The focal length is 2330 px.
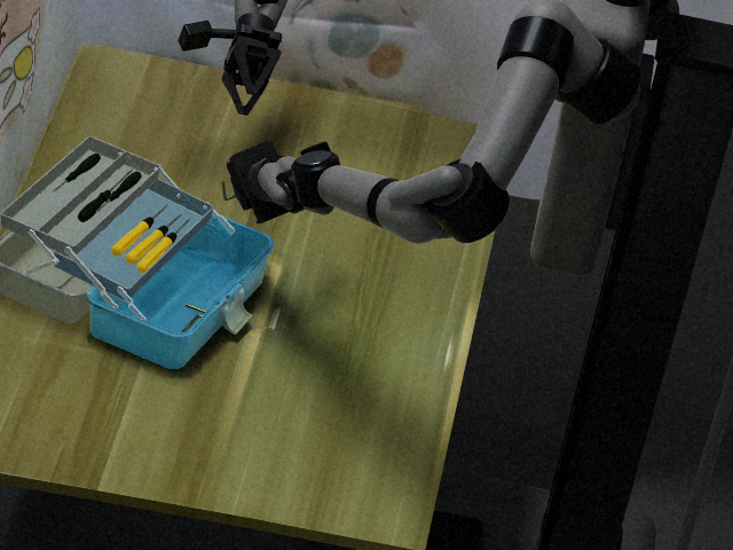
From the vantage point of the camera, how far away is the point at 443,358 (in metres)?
3.276

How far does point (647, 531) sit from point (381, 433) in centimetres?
88.1

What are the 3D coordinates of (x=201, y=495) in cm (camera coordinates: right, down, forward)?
(-21.2, 28.3, 299.0)

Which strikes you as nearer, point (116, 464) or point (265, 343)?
point (116, 464)

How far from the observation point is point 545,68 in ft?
9.463

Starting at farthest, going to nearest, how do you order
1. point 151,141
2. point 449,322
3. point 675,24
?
1. point 151,141
2. point 449,322
3. point 675,24

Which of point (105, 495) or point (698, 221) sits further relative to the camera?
point (698, 221)

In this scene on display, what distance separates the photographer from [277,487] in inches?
118.94

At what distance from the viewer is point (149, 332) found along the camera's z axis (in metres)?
3.153

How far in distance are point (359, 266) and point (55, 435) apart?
1.931 feet

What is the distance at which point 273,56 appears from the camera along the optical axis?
3.385 meters

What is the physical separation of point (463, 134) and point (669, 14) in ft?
2.130

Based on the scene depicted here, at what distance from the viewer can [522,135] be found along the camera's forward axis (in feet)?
9.363

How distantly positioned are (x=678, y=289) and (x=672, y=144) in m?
0.242

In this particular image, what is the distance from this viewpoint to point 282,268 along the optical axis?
3.387 meters

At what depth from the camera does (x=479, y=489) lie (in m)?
3.877

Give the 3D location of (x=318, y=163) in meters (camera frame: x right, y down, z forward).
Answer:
(-0.062, -0.145, 3.032)
